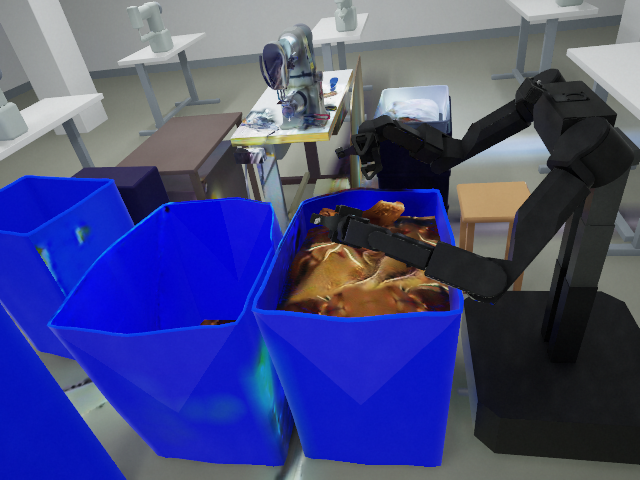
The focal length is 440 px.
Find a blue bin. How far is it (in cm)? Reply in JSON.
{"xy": [381, 413], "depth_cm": 138.2}
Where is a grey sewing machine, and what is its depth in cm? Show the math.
Pixel: (293, 43)
Opposite edges: (281, 33), (303, 128)
Size in pixels = √((303 - 281)² + (128 - 33)²) = 98 px
True size ≈ 44.6 cm
Depth = focal length · true size / size in pixels = 440 · 44.6 / 98 = 200.2 cm
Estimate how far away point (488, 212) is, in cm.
196.3
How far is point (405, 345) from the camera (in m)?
1.177
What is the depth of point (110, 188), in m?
1.976
